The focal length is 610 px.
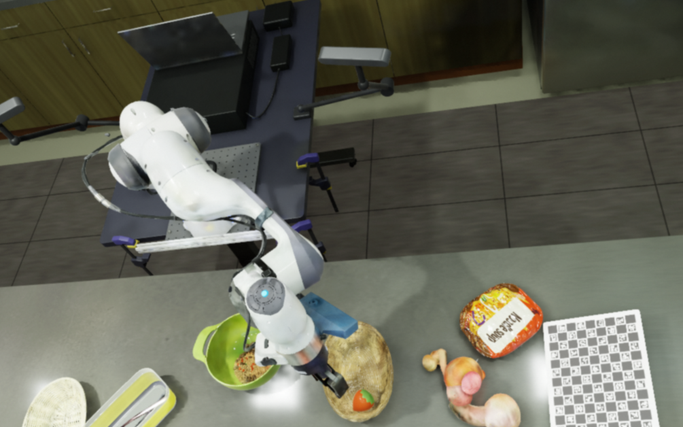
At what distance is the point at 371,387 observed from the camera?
1370 millimetres

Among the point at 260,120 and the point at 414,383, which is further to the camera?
the point at 260,120

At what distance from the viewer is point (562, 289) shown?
140.0 centimetres

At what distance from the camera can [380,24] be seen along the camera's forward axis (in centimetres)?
283.0

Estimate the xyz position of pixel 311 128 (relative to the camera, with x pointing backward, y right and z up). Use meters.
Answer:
(-2.038, -0.099, 0.279)

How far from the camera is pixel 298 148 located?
1984 mm

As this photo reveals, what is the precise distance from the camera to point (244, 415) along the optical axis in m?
1.413

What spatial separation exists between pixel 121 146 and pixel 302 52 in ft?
3.753

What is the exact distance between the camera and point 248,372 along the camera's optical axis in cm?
145.7

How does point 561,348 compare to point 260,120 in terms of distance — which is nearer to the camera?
point 561,348

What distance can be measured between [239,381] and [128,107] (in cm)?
67.2

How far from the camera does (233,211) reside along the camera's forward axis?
1.173m

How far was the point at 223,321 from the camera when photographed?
146.9 cm

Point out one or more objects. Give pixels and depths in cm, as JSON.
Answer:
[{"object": "food packet", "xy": [512, 319], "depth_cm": 134.4}, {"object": "green bowl", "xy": [219, 369], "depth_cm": 145.5}, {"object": "yellow plastic container", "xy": [108, 417], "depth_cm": 146.3}]

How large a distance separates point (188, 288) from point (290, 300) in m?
0.715

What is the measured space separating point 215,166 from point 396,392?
0.961m

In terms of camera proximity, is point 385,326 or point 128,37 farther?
point 128,37

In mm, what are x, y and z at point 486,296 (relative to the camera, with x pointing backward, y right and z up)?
(-1394, 332, -190)
